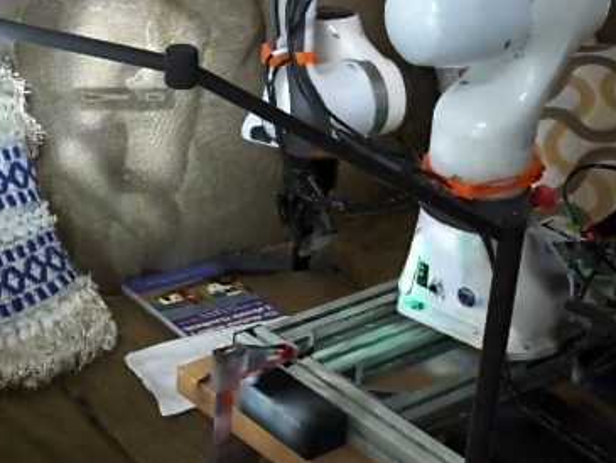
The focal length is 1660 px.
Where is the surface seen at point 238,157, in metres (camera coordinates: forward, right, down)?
(2.547, -0.106, -0.112)

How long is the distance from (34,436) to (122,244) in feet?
1.41

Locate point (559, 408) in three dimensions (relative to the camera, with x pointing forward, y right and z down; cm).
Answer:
(169.2, 25.7, 18.0)

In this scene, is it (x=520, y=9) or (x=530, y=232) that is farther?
(x=530, y=232)

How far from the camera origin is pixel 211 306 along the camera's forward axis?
2412mm

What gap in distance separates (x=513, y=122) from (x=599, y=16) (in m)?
0.14

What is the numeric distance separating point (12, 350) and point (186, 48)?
3.523 ft

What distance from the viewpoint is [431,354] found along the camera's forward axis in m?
1.83

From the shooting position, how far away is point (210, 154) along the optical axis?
2.51 m

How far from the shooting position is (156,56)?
3.867 feet

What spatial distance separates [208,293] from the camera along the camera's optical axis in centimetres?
245.3

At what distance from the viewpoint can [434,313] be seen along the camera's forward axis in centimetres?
180.1

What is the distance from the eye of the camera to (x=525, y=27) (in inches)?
66.14

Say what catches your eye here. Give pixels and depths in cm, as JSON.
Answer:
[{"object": "booklet", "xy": [203, 311], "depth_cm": 239.6}, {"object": "black remote control", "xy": [279, 266], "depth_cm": 253.3}]

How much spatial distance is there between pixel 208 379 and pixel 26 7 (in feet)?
2.84

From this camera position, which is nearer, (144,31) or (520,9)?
(520,9)

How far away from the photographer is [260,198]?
2.60 metres
